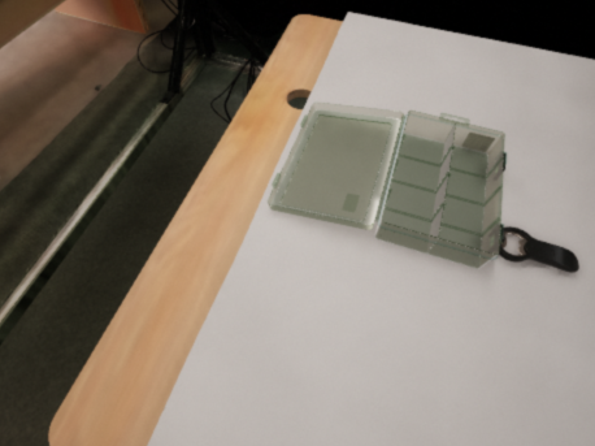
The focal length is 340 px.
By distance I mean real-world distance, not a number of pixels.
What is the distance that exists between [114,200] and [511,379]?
4.238 ft

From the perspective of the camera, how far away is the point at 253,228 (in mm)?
419

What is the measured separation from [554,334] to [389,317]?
0.175 metres

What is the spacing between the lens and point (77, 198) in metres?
1.248

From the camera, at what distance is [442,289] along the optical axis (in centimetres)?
38.2

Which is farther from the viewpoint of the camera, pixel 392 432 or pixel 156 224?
pixel 156 224

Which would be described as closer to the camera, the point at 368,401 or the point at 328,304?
the point at 368,401

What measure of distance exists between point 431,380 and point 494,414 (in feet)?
0.202

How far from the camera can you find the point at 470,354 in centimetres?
34.6

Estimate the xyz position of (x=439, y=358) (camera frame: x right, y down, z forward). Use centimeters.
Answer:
(14.6, 13.8, 34.3)

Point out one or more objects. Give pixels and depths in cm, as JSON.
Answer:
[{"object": "black bottle opener", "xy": [543, 254], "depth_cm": 39.3}, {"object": "grey-green plastic organizer box", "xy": [439, 193], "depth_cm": 43.1}]

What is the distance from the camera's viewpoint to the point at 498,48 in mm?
622

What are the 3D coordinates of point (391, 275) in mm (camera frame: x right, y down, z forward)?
(109, 60, 390)

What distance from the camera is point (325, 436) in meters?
0.306

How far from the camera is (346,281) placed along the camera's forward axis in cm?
38.5

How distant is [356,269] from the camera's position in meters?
0.393

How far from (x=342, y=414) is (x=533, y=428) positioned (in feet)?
0.587
